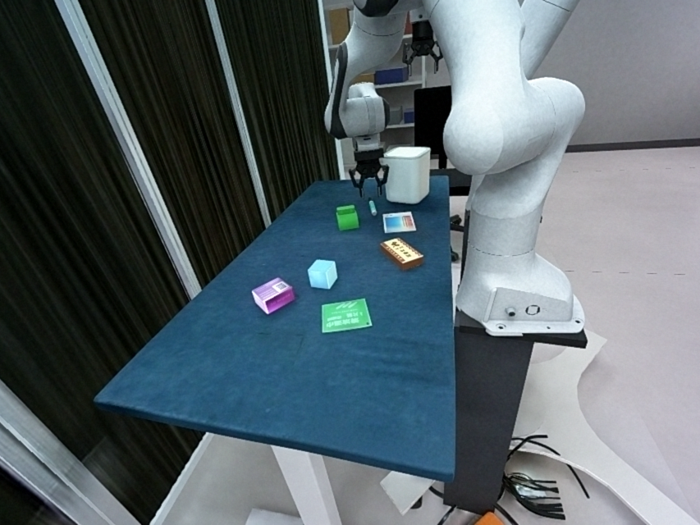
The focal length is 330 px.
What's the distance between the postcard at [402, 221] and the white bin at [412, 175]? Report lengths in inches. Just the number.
7.1
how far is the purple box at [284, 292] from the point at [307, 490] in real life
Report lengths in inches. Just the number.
17.6
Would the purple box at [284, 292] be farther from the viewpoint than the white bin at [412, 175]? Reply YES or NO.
NO
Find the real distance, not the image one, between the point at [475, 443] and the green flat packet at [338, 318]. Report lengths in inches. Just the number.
18.6
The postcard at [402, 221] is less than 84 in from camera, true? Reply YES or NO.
YES
